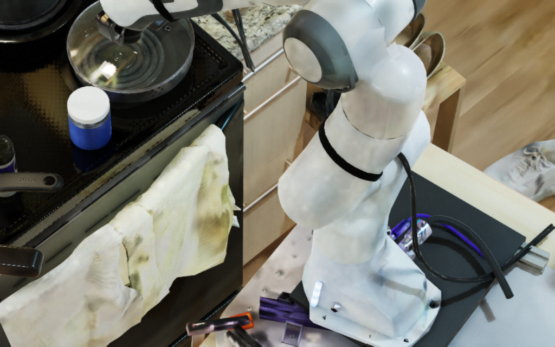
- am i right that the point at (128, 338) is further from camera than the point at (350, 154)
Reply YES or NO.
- YES
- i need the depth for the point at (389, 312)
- The point at (389, 312) has a depth from the camera of 3.07 m.
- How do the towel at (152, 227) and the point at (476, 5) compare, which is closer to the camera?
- Of the towel at (152, 227) and the point at (476, 5), nearest the camera position is the towel at (152, 227).
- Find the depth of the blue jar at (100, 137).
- From where the picture was taken, the blue jar at (100, 137) is about 3.13 m away.
